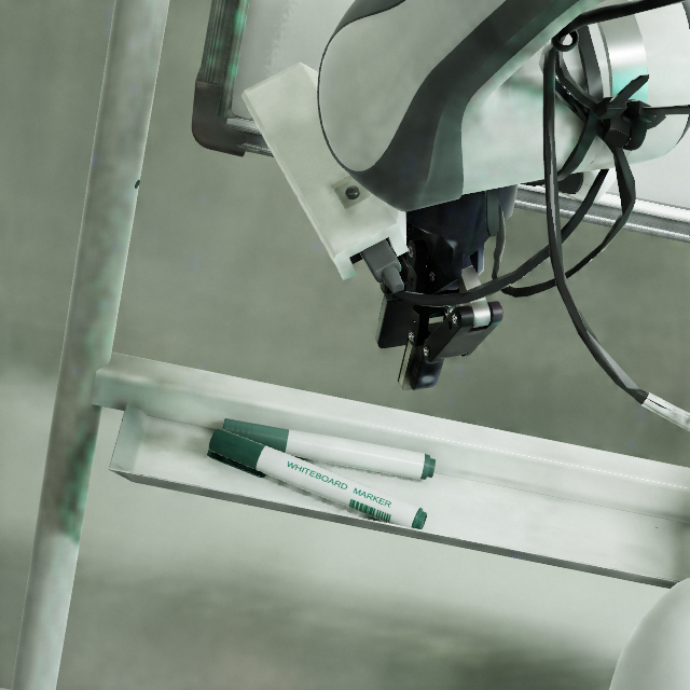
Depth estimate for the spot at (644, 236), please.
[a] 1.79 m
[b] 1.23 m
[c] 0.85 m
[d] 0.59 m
[a]
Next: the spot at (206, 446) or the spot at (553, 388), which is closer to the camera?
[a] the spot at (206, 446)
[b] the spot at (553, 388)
[a]
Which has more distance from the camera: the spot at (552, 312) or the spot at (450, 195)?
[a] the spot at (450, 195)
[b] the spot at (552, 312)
[b]
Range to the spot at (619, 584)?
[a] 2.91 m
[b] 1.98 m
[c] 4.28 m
[b]
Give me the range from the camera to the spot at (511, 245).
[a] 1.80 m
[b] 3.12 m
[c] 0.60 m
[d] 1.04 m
[a]
